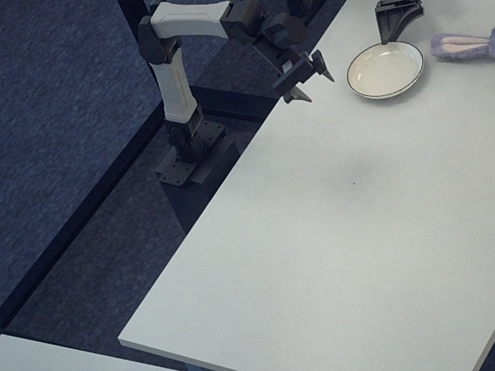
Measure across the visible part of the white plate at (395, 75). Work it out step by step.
Actual span ~ 18.3 cm
Edges: (350, 87), (420, 52)
Span in pixels = sqrt((420 - 350)**2 + (87 - 52)**2) = 78 px
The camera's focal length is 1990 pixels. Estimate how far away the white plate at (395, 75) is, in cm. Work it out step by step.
Depth = focal length * actual span / span in pixels = 1990 * 18.3 / 78 = 466.9 cm
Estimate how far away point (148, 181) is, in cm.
576.4
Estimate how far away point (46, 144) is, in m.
6.005
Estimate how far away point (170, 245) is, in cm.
555.7
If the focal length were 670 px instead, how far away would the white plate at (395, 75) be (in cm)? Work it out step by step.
Depth = focal length * actual span / span in pixels = 670 * 18.3 / 78 = 157.2 cm
